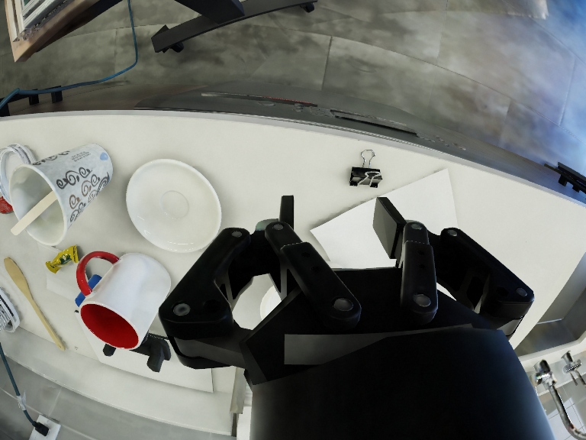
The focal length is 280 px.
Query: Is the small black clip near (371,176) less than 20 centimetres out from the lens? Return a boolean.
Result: False
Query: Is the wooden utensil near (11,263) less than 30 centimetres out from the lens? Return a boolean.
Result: False
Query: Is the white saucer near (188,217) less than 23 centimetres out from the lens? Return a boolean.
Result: False
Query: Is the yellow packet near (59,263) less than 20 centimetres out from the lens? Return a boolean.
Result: False
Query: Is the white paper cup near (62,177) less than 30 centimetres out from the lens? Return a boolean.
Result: True
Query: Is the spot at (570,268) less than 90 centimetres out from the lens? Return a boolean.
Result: True
